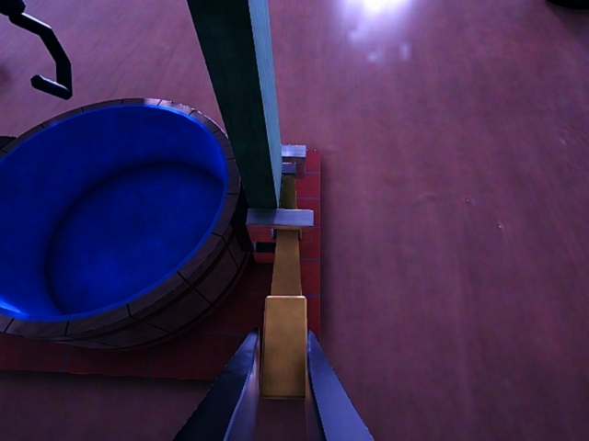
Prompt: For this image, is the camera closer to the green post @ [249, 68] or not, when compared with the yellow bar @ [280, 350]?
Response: yep

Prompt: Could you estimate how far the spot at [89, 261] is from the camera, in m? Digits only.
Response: 0.15

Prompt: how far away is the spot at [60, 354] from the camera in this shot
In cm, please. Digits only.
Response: 13

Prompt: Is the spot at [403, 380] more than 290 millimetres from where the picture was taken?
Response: nope

